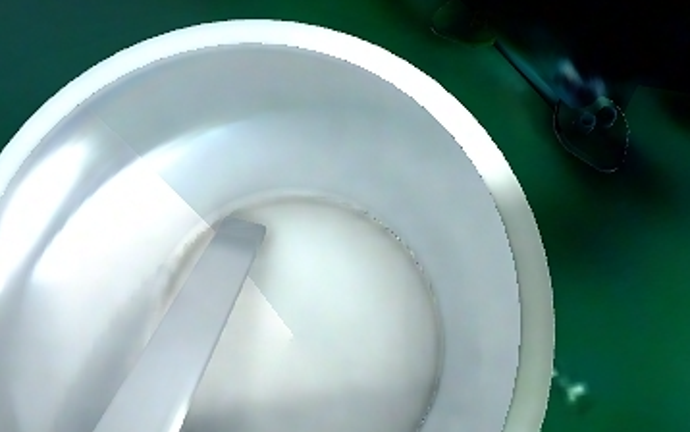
- the spot at pixel [542, 24] z distance from camera: 43.1 centimetres
- closer to viewer the spot at pixel [421, 174] vs the spot at pixel [322, 213]: The spot at pixel [421, 174]
- distance camera to the spot at pixel [399, 122]: 27.1 centimetres
- closest to lens, the spot at pixel [334, 207] or the spot at pixel [211, 124]: The spot at pixel [211, 124]
- Euclidean distance the spot at pixel [542, 24] to the spot at pixel [211, 124]: 23.8 centimetres
